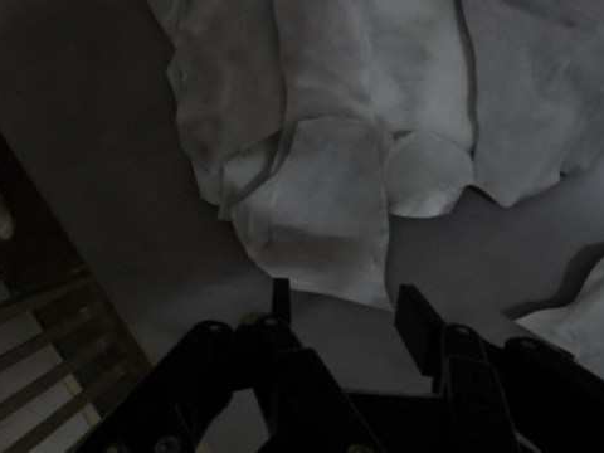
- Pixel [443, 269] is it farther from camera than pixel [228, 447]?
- no
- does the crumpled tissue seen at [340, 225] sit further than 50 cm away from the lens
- no
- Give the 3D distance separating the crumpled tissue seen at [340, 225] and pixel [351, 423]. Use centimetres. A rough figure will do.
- 16 cm
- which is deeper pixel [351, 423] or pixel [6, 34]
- pixel [6, 34]
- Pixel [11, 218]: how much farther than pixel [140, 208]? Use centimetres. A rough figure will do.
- 106 cm
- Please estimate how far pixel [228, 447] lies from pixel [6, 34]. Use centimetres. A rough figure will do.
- 42 cm
